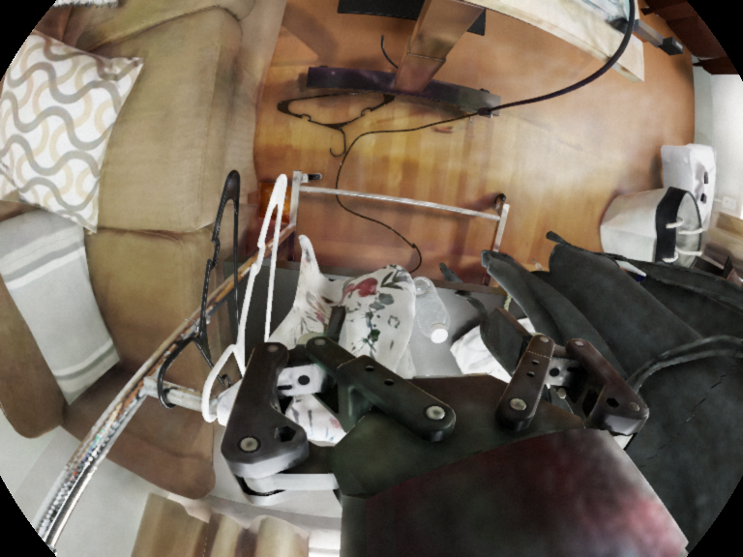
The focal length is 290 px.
**Across and up/down, how far is the black clothes hanger at (232,188) from where the TCP is pointing? Reply in plain English.**
The move is 0.214 metres to the left and 0.080 metres up.

**Could you estimate how far the white clothes hanger at (277,190) is from the camera? Reply in plain English.**
The depth is 0.339 metres.

**How far above or below the gripper's pointing line is the white clothes hanger at (277,190) in the wrist camera image? Reply in plain English.**
Nudge it 0.071 metres up.

**Gripper-to-pixel (662,321) alignment offset, please. Reply in plain English.**
Adjust 0.338 metres to the right and 0.050 metres down.

**Left or right of the gripper: the white clothes hanger at (277,190)? Reply in plain English.**
I'm going with left.

**Which direction and how far sideways to align the fingertips with pixel (309,422)? Reply in plain English.**
0.084 metres to the left to line up with pixel (309,422).

**How far do the arm's fingertips sit from pixel (604,338)? Reply in plain English.**
The fingertips are 0.321 metres from pixel (604,338).

